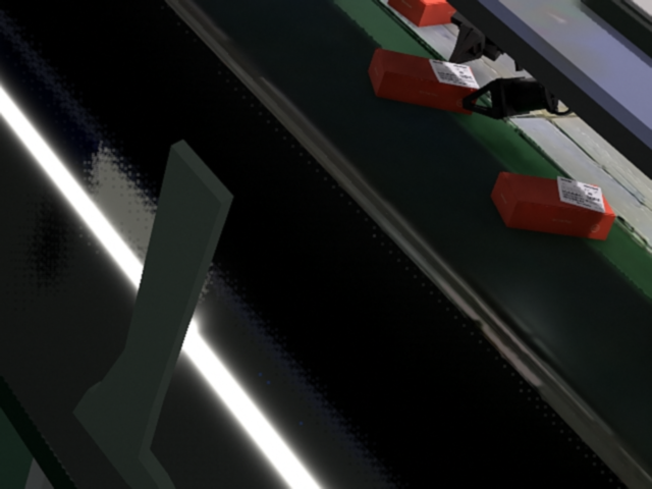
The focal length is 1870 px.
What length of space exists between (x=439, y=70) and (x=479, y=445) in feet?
3.32

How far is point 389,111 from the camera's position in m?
3.22

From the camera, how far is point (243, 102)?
10.049 ft

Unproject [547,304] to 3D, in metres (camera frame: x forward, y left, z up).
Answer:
(2.827, -0.335, -0.090)

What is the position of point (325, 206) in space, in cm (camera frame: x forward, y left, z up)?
(285.6, 0.1, 5.8)

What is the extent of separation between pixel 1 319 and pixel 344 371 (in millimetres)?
461

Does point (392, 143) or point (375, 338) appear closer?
point (375, 338)

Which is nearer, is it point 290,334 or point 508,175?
point 290,334

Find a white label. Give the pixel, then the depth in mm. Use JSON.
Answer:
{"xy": [453, 71], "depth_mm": 3298}

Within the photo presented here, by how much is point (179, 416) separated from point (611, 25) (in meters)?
0.89

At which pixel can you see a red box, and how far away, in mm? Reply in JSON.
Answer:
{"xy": [517, 217], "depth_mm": 2984}

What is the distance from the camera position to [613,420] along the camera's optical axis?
261.3 cm

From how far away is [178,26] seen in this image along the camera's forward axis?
10.583ft

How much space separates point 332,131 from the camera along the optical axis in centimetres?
309.0

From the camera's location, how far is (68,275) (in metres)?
2.50

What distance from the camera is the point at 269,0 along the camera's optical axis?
135.98 inches

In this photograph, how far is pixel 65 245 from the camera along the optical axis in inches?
100.66

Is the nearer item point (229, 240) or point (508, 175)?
point (229, 240)

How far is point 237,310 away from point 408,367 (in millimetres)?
245
